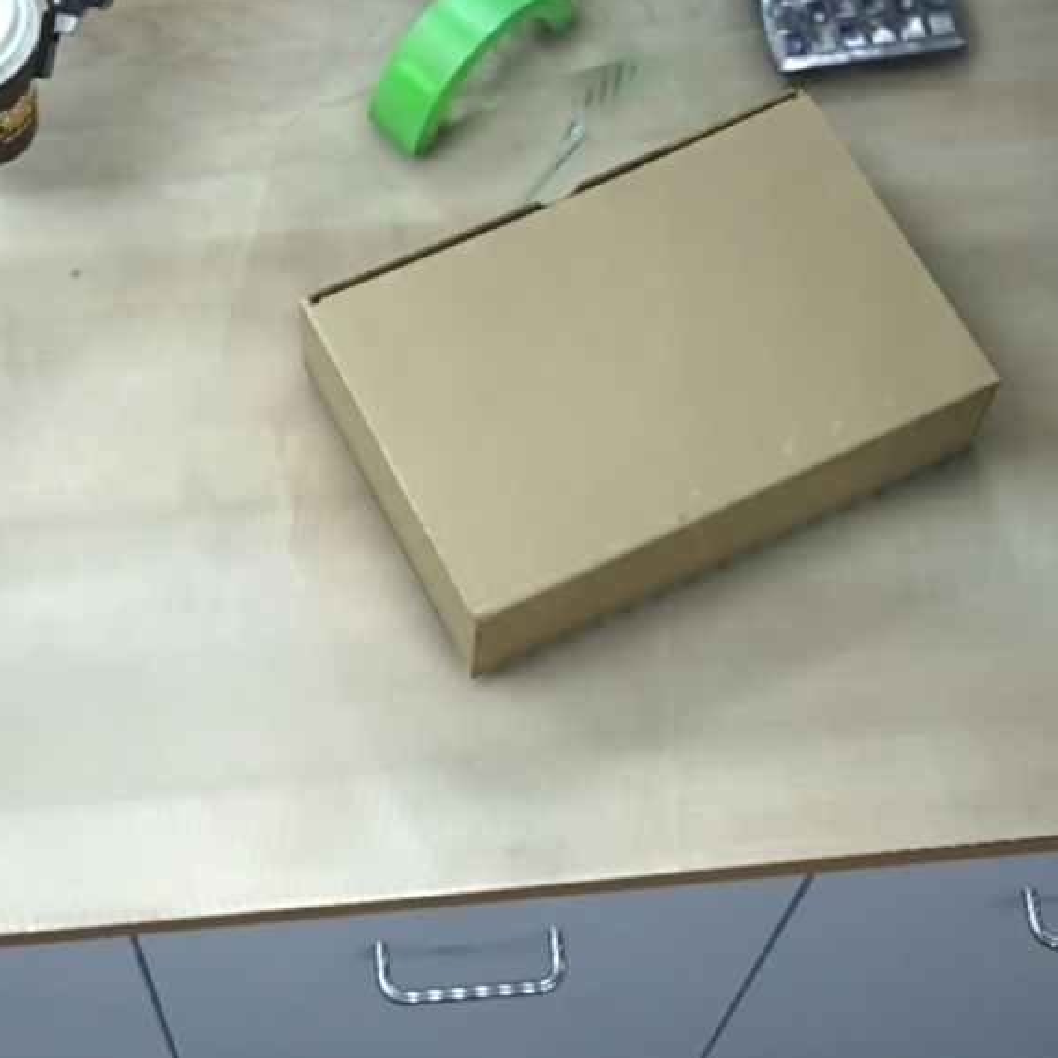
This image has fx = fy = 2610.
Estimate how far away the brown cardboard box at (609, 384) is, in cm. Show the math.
True size ≈ 32.9 cm
Endpoints: (373, 495), (908, 245)
Size in pixels = √((908 - 373)² + (495 - 245)²) = 591 px
Depth = focal length · true size / size in pixels = 2610 · 32.9 / 591 = 145.3 cm
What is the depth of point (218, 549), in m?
1.48
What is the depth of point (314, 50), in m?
1.62
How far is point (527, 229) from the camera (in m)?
1.47
